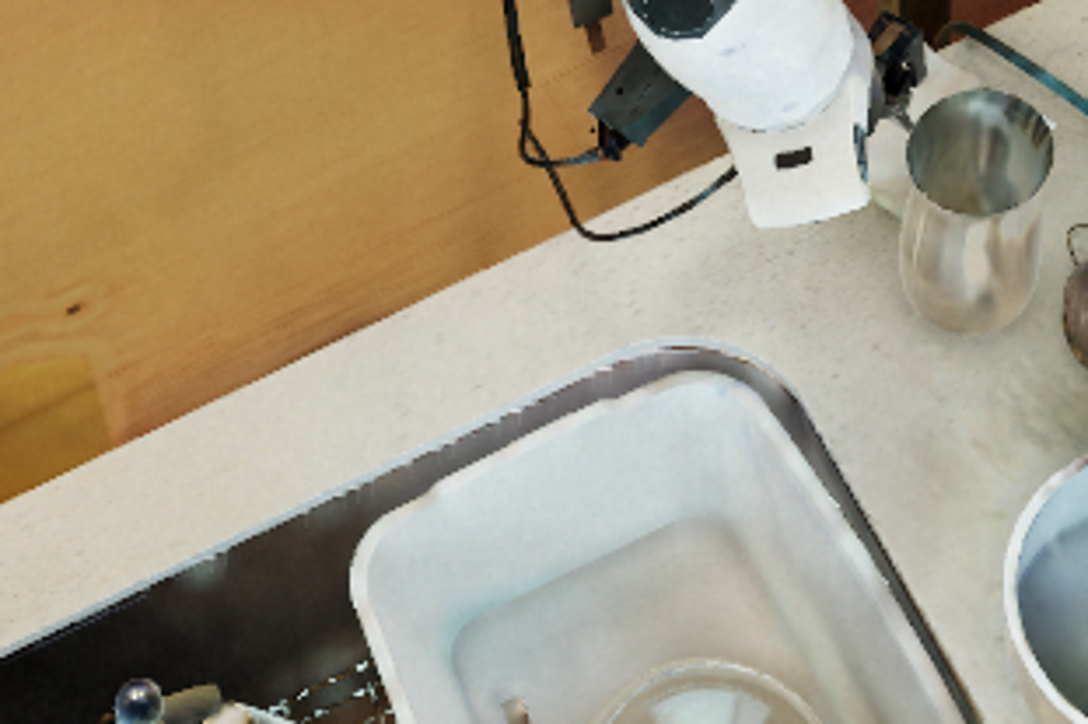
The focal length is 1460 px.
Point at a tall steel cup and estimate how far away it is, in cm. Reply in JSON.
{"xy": [963, 208], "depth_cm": 94.7}
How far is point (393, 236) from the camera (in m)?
2.161
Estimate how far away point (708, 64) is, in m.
0.689
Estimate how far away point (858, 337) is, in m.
0.950
